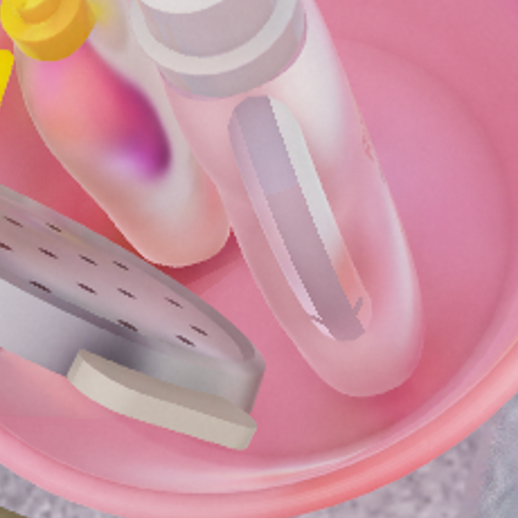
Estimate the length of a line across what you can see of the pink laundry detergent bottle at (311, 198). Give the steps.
Physical span ~ 6.9 cm
Opposite edges: (236, 236), (380, 165)
Span in pixels = sqrt((380 - 236)**2 + (236 - 165)**2) = 161 px
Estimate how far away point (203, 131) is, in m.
0.45
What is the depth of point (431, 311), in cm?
63.2
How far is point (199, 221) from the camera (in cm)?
62.0
